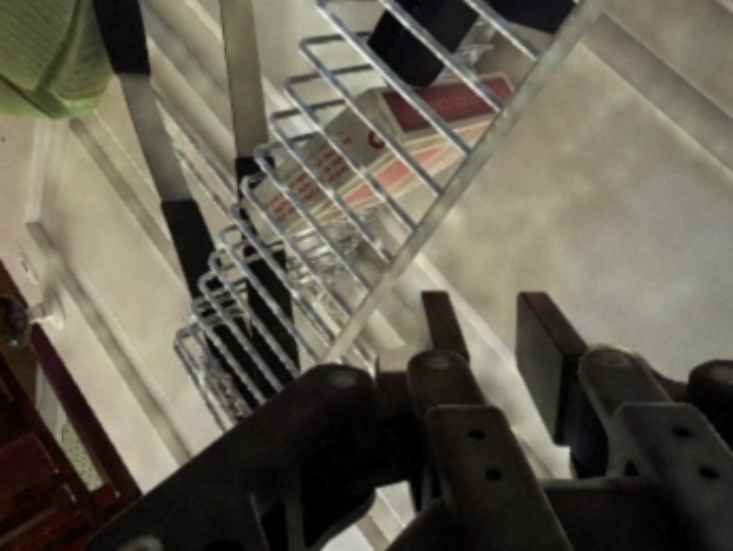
Operator: what is distance of the surface at [47, 293] to the camera
Measure in inches. Answer in JSON.
Robot: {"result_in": 26.5}
Operator: what is distance of the surface at [676, 251] to the camera
Measure in inches. Answer in JSON.
Robot: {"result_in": 9.5}
Operator: what is distance of the surface at [96, 494] to the camera
Measure in inches. Answer in JSON.
Robot: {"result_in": 72.1}
Operator: what is distance of the surface at [306, 448] to the camera
Measure in inches. Answer in JSON.
Robot: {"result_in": 4.1}
